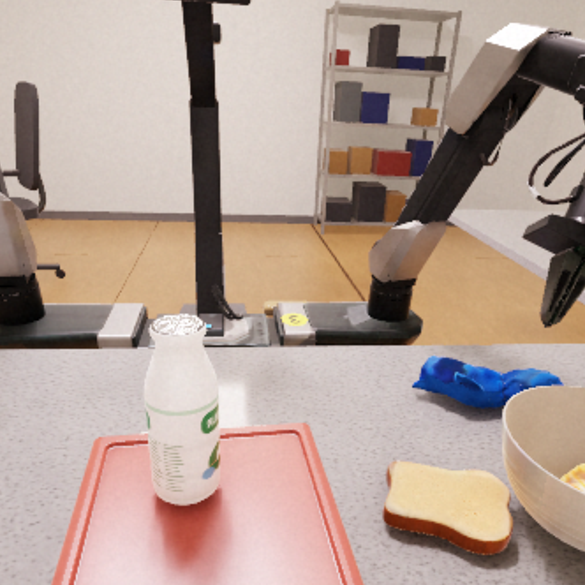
What's the camera's distance to the blue cloth near x=462, y=381 in inches? A rough figure will do. Just the number.
=> 25
Depth to the brown toast slice near x=481, y=503, please. In inches, please. A rough figure will do. Just the number.
=> 18
What's the camera depth reading for the white yogurt drink bottle near x=177, y=392 in inches? A rough figure will do. Just the number.
=> 13
